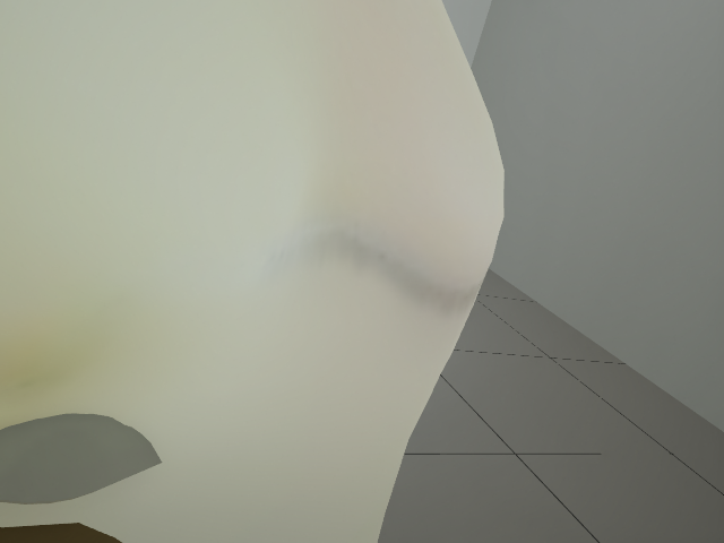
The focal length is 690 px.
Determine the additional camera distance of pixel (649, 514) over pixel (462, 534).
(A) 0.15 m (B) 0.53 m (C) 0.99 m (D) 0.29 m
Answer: D
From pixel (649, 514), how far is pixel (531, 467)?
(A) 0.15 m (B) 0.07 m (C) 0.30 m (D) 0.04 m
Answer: C
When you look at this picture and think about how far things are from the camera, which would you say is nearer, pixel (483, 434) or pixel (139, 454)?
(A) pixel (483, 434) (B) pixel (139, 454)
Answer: B
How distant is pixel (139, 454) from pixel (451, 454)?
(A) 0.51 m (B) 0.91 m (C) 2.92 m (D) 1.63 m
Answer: D
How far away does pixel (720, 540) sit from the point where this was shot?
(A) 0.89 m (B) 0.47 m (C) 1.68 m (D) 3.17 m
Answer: C
